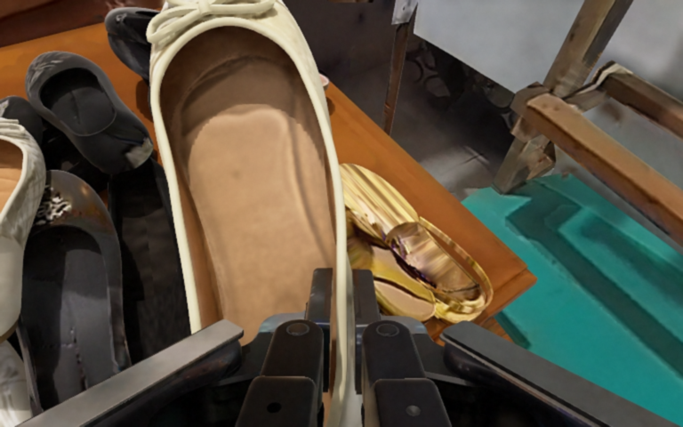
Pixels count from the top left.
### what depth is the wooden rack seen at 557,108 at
18.2 in.

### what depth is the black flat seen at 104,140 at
14.4 in.

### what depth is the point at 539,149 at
24.8 in.

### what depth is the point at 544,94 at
18.7 in.

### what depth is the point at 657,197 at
15.8 in.

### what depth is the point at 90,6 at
25.7 in.

